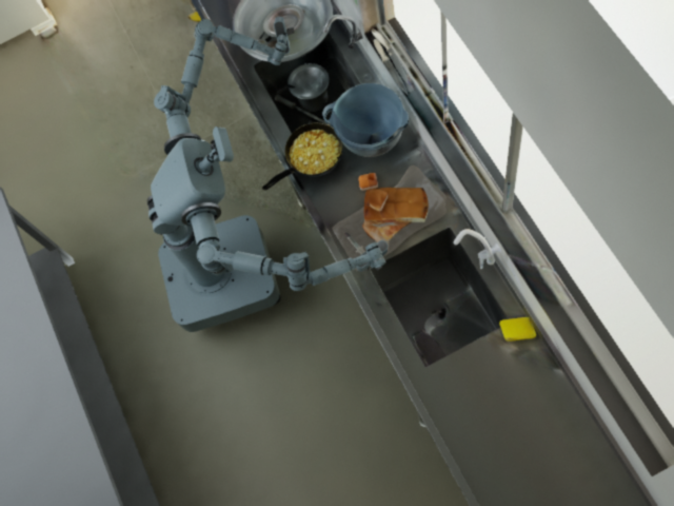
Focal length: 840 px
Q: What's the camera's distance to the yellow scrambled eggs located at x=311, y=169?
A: about 3.87 m
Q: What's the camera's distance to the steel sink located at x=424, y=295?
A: about 3.94 m
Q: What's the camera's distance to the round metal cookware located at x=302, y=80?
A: about 4.29 m
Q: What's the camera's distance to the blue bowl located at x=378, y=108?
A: about 3.92 m
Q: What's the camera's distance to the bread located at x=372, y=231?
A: about 3.74 m
